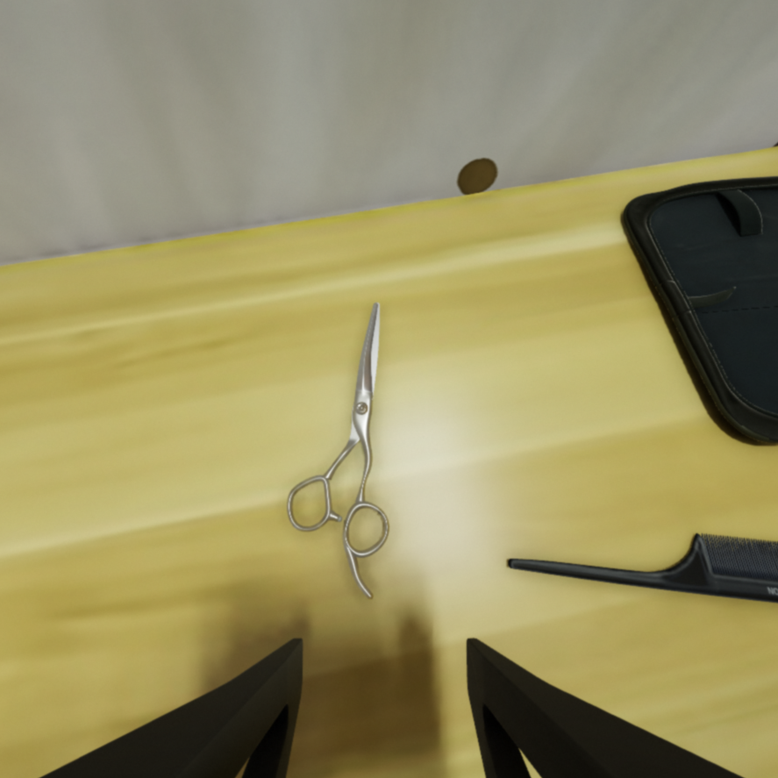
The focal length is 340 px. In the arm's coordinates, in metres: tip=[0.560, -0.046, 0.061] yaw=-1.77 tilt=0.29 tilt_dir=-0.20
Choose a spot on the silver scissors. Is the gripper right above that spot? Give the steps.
Silver scissors: at (357, 431)
Going straight down, the gripper lands at: (382, 594)
Offset right in the picture ≈ -0.014 m
Offset up in the picture ≈ 0.081 m
Picture right, in the arm's axes = (cos(yaw), sin(yaw)) = (cos(-1.77), sin(-1.77)) = (-0.198, -0.980)
Picture up, in the arm's axes = (-sin(yaw), cos(yaw)) = (0.980, -0.198)
Move = offset right · picture right + offset up · picture up = -0.014 · (-0.198, -0.980) + 0.081 · (0.980, -0.198) = (0.082, -0.002) m
Goal = tip + move = (0.560, -0.046) + (0.082, -0.002) = (0.642, -0.048) m
Length of the move = √(0.082² + (-0.002)²) = 0.082 m
Lined up (within 0.02 m)? 0.082 ≥ 0.02, so no
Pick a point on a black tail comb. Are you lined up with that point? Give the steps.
Black tail comb: at (717, 562)
Going straight down, the gripper lands at: (382, 594)
Offset right in the picture ≈ 0.170 m
Offset up in the picture ≈ 0.014 m
Picture right, in the arm's axes = (cos(yaw), sin(yaw)) = (cos(-1.77), sin(-1.77)) = (-0.198, -0.980)
Picture up, in the arm's axes = (-sin(yaw), cos(yaw)) = (0.980, -0.198)
Move = offset right · picture right + offset up · picture up = 0.170 · (-0.198, -0.980) + 0.014 · (0.980, -0.198) = (-0.020, -0.169) m
Goal = tip + move = (0.560, -0.046) + (-0.020, -0.169) = (0.540, -0.215) m
Length of the move = √((-0.020)² + (-0.169)²) = 0.170 m
Lined up (within 0.02 m)? 0.170 ≥ 0.02, so no
